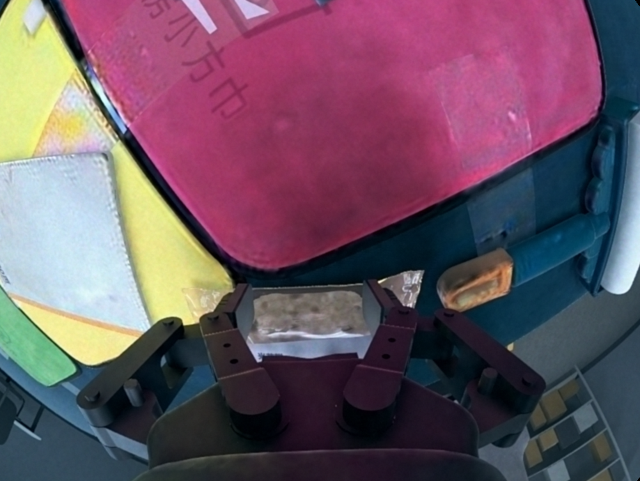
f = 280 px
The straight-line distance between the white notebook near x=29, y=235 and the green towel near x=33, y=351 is 28.3 centimetres.
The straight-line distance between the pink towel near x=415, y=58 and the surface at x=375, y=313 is 11.9 centimetres.
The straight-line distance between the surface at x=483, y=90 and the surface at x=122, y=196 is 20.3 centimetres.
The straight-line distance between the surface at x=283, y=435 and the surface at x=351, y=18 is 14.8 centimetres.
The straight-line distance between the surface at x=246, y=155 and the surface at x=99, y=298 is 16.3 centimetres.
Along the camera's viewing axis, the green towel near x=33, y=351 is 23.2 centimetres out.
